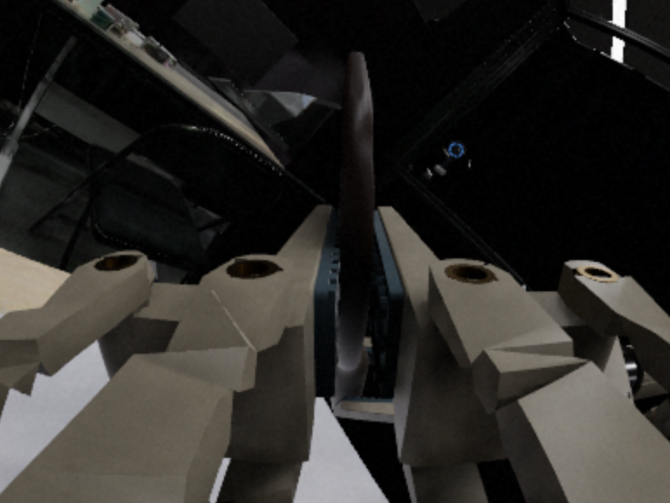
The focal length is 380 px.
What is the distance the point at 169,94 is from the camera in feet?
2.718

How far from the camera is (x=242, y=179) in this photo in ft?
2.884

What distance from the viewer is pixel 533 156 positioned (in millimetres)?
1281

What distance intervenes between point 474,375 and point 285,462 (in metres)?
0.031

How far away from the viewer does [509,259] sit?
1.192 meters

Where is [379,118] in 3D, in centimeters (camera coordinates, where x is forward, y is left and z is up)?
(136.4, -16.6, 50.1)

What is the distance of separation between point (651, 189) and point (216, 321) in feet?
4.788

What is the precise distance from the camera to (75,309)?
0.030 meters

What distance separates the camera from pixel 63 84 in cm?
134.7

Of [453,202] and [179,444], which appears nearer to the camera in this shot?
[179,444]

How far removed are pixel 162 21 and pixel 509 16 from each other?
5.055ft

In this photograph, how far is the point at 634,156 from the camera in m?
1.023

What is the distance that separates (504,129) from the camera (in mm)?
1378

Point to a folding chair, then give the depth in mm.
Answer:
(144, 215), 950 mm

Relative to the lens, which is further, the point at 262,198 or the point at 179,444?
the point at 262,198

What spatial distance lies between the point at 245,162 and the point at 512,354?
834mm

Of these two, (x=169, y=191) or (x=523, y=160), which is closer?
(x=169, y=191)

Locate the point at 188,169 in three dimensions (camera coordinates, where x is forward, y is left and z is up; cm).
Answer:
(81.4, 33.8, 18.8)
